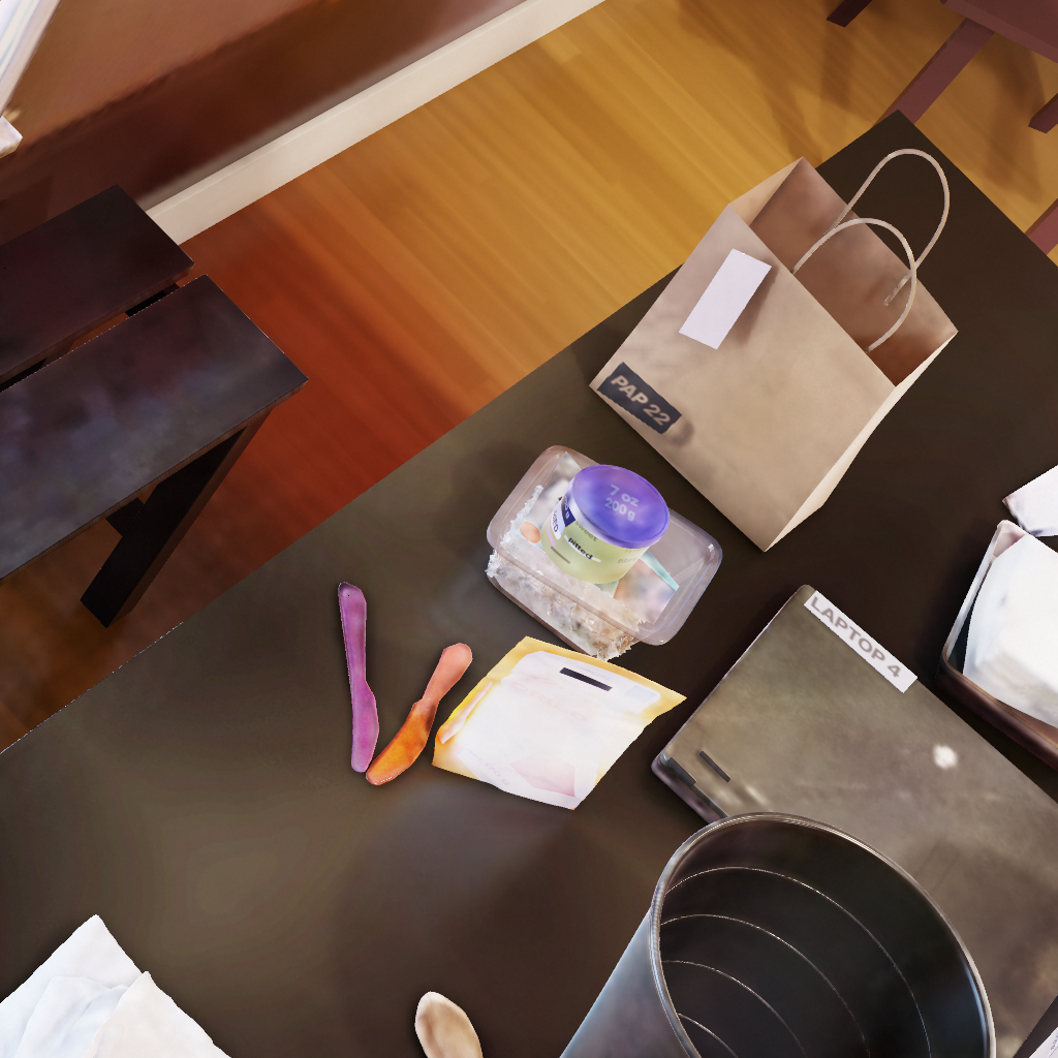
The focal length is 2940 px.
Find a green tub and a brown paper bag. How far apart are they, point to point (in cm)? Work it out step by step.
Green tub: at (624, 503), depth ≈ 244.0 cm
Brown paper bag: at (764, 373), depth ≈ 255.8 cm
Offset in the image plane ≈ 17.0 cm
Depth offset = 255.8 - 244.0 = 11.8 cm
Total distance = sqrt(offset in the image plane^2 + depth offset^2) = sqrt(17.0^2 + 11.8^2) = 20.7 cm
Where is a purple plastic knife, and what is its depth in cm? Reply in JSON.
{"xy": [360, 701], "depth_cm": 234.5}
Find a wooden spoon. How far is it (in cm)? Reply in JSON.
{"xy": [447, 1024], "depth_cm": 220.2}
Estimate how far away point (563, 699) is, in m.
2.28
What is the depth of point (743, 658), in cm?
255.3
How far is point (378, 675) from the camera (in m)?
2.38
